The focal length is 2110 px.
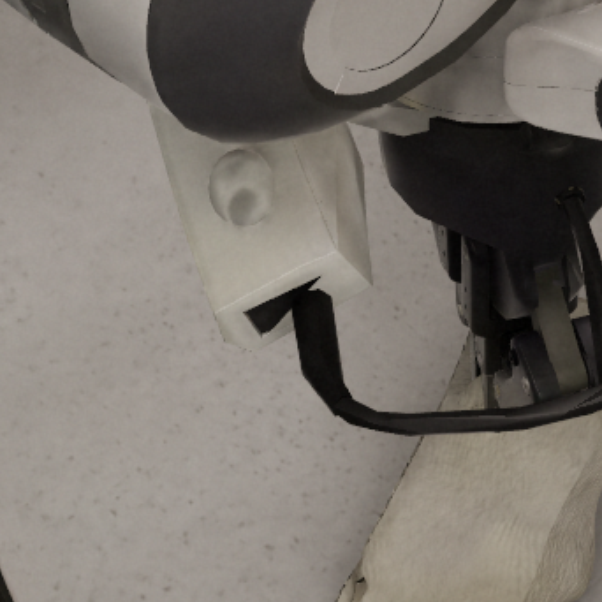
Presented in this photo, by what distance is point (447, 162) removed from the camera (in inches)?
22.73

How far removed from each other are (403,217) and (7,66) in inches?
8.39

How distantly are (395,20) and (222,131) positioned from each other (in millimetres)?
44

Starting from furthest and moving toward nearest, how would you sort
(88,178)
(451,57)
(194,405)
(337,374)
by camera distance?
1. (88,178)
2. (194,405)
3. (337,374)
4. (451,57)

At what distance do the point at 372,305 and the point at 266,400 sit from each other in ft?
0.206

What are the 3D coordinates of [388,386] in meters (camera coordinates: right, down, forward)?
(0.035, 0.034, 0.838)

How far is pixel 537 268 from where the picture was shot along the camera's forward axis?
60.9 centimetres

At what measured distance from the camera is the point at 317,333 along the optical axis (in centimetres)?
51.7

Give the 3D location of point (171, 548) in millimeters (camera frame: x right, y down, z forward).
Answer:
(-49, 94, 800)

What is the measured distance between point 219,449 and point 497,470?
0.485 ft

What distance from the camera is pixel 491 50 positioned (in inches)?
20.86

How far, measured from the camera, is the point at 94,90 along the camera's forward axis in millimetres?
966

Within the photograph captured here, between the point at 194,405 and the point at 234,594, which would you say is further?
the point at 194,405

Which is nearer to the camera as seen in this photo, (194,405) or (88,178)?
(194,405)

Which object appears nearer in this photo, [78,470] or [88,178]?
[78,470]

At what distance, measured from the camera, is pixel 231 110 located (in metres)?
0.444

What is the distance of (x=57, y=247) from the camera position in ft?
2.974

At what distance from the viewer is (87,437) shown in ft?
2.752

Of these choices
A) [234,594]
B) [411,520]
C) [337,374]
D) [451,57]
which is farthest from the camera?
[234,594]

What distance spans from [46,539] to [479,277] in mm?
253

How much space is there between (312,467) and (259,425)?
0.100 ft

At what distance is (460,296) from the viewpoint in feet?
2.247

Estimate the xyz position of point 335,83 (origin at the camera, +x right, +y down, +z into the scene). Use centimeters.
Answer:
(0.7, -4.6, 44.7)
